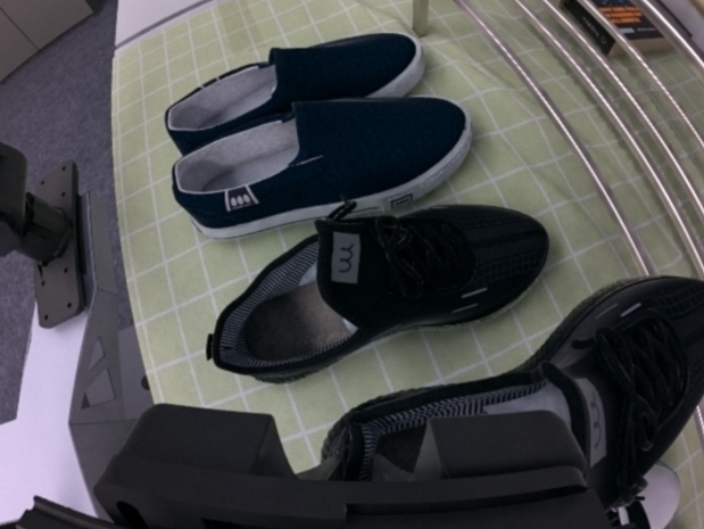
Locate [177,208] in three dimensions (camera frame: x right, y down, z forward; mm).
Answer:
(-175, -56, 370)

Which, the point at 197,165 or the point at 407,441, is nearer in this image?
the point at 407,441

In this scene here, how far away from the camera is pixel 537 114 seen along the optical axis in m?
0.349

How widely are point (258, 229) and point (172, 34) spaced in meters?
0.363

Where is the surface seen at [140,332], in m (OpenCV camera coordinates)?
(-0.202, 0.065, 0.337)

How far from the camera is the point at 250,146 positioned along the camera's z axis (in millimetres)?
331

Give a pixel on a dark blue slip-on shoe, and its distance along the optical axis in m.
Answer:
(392, 147), 0.301 m

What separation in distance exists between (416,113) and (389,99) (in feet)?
0.092

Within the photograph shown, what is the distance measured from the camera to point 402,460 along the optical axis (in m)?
0.184

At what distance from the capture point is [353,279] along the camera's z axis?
0.737 feet

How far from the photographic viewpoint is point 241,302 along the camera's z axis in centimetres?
24.5

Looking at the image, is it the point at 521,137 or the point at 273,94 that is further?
the point at 521,137

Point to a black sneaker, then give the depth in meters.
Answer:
(430, 264), 0.249 meters

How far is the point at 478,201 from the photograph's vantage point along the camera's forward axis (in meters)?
0.337

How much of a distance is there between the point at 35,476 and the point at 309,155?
1.519ft

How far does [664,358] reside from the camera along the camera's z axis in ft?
0.472

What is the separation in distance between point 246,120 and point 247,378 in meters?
0.219

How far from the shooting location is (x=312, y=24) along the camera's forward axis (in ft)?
1.395

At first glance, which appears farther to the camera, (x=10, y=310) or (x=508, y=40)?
(x=10, y=310)
